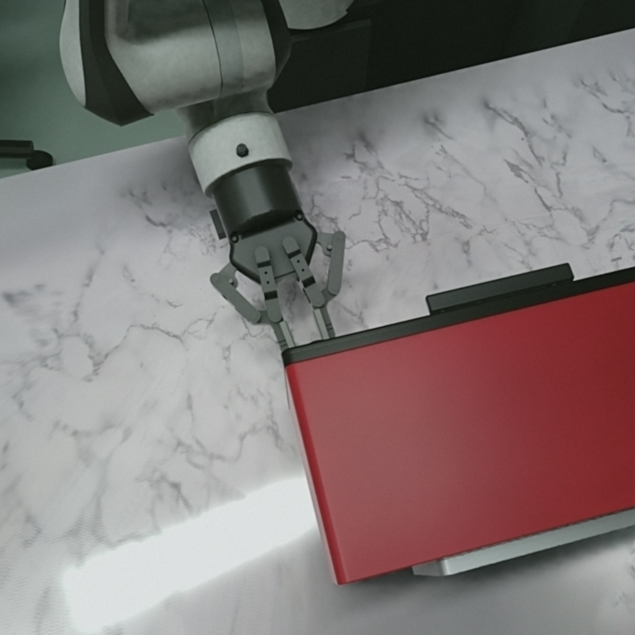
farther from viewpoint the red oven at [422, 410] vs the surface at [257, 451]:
the surface at [257, 451]
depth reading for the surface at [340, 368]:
57 centimeters
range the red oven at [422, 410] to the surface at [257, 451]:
24 centimeters
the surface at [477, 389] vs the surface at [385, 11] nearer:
the surface at [477, 389]
